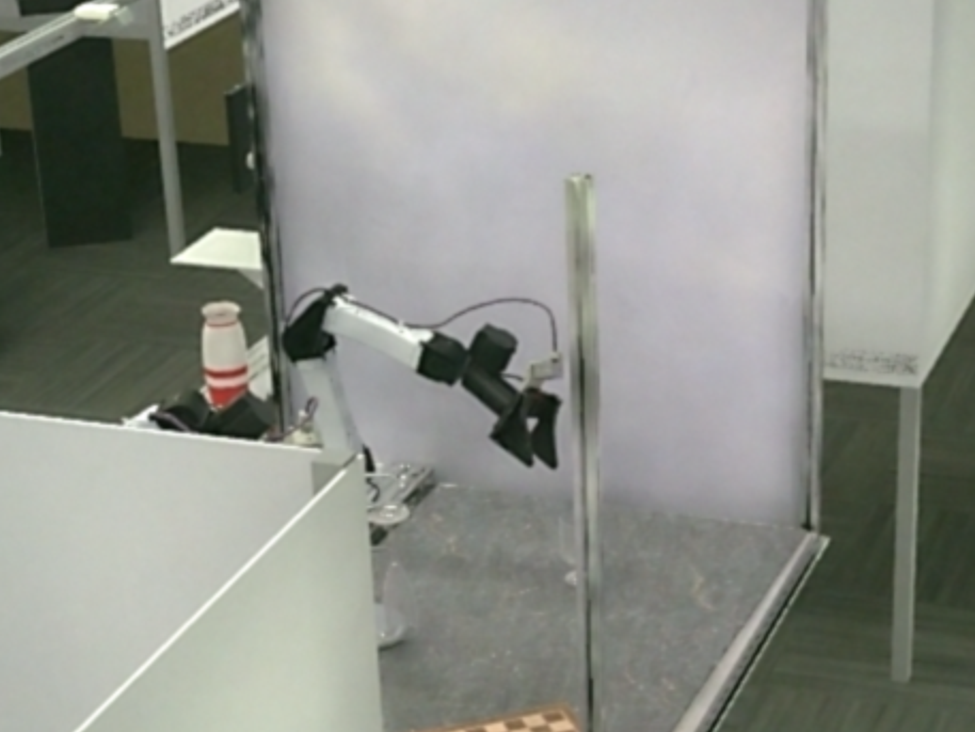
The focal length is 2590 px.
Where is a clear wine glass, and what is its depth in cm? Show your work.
Location: (402, 622)
Edges: (388, 506), (400, 640)
Size in the image = √((400 − 388)² + (640 − 506)²) = 135 px
Physical size ≈ 22.0 cm
Distance = focal length × physical size ÷ size in the image = 2590 × 22.0 ÷ 135 = 422.1 cm
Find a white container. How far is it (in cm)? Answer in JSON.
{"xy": [218, 363], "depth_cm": 507.6}
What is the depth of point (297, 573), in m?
2.458
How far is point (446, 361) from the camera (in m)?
4.347
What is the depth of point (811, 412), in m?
4.520
